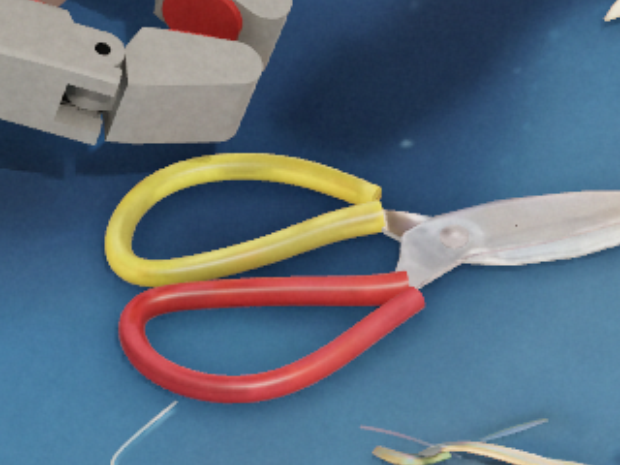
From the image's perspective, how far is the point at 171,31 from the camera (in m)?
2.063

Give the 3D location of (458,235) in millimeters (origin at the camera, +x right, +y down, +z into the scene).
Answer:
(53, 1, 2091)

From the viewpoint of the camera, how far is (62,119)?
2.062 meters

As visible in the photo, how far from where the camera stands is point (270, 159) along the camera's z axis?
6.939 ft

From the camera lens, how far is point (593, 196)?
210.3cm

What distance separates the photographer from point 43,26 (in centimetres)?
204.7

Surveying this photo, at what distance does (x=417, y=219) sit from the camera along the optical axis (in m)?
2.102

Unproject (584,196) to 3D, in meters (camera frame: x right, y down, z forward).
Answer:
(0.099, -0.013, 2.103)

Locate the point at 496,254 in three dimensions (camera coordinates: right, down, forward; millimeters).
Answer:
(67, 8, 2091)

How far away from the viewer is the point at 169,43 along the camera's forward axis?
6.756ft

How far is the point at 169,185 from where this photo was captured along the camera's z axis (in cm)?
211.2

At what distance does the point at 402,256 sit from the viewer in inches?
82.18
